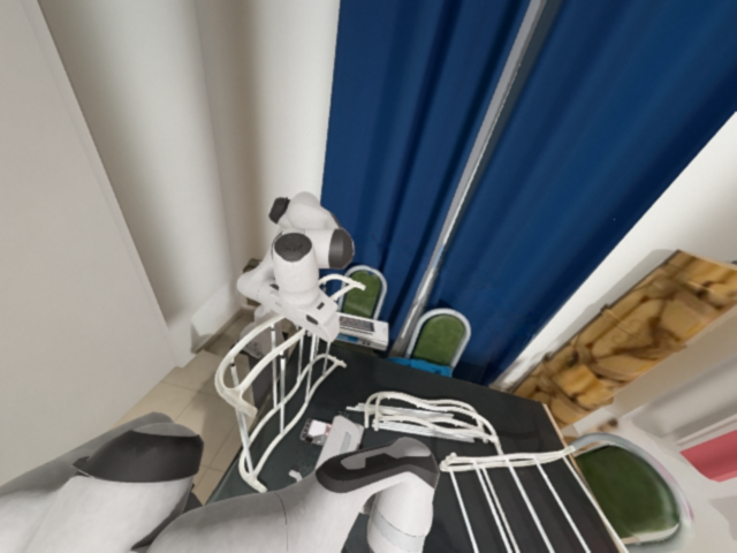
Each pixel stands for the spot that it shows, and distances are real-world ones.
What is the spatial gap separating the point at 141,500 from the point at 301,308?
310 millimetres

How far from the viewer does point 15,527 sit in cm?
20.8

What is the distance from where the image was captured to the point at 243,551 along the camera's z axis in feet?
0.671

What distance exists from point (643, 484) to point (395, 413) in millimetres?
926

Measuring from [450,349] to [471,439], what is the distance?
51.5cm

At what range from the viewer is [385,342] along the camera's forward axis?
151.0 cm

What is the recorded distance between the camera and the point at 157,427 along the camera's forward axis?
26.1 centimetres

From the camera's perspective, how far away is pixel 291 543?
0.230m

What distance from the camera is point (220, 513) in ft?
0.727

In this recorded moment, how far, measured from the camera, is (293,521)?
0.245m

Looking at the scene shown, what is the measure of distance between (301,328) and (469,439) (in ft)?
2.884

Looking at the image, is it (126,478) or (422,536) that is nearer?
(126,478)

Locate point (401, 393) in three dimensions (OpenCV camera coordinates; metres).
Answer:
(0.150, 0.535, 1.003)

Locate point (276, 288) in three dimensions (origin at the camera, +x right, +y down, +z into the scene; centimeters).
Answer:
(-22.5, 3.0, 53.8)

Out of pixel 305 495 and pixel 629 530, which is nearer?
pixel 305 495

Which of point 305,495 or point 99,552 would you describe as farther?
point 305,495

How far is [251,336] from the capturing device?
1.802ft
